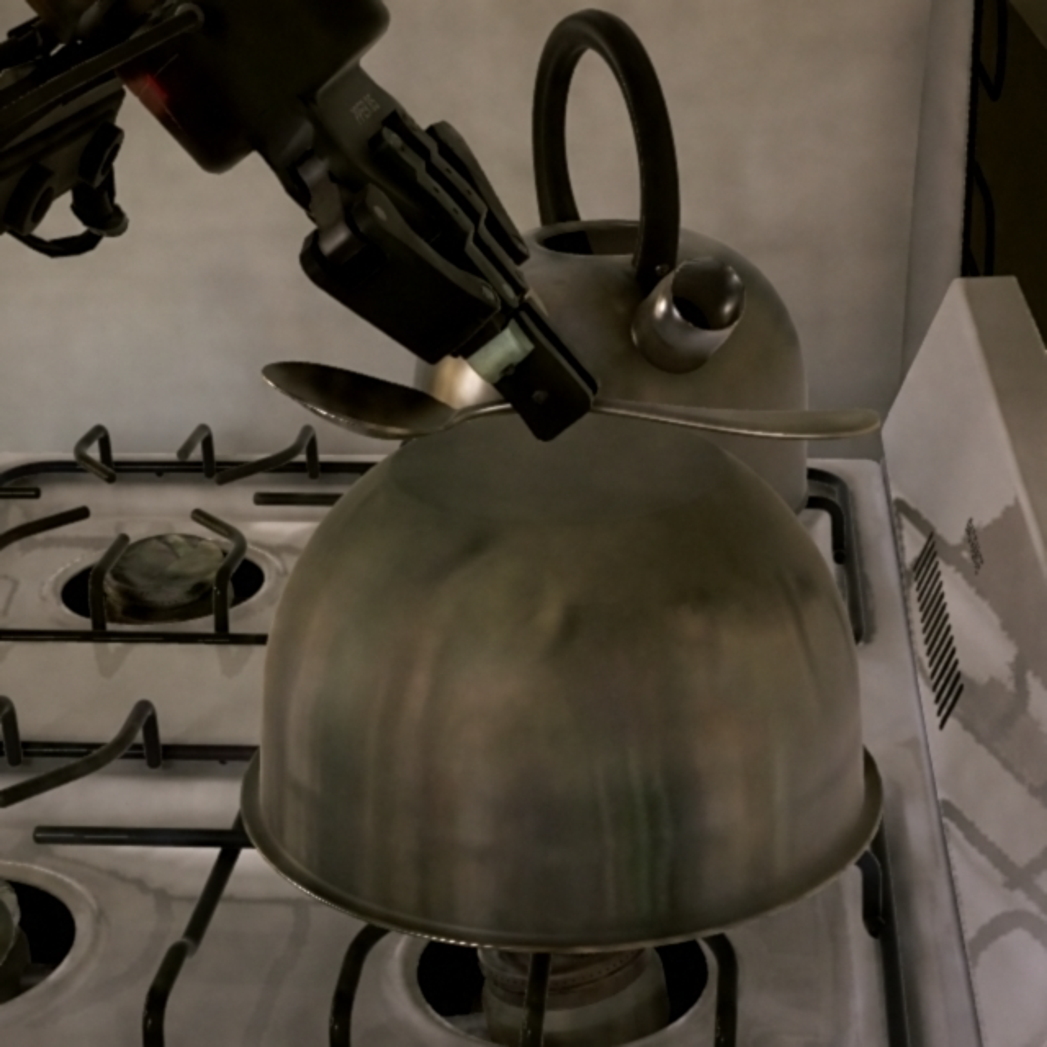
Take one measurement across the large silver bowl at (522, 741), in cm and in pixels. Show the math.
Real size: about 18.7 cm
Opposite edges: (261, 683), (860, 683)
Apparent size = 860 - 261 = 599 px
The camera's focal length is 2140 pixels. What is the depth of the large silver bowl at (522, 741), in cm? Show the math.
Distance = focal length * real size / apparent size = 2140 * 18.7 / 599 = 66.8 cm
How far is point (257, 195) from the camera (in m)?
1.229
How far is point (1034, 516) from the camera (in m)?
0.801
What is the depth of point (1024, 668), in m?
0.734
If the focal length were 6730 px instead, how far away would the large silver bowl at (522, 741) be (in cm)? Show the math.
Distance = focal length * real size / apparent size = 6730 * 18.7 / 599 = 210.1 cm
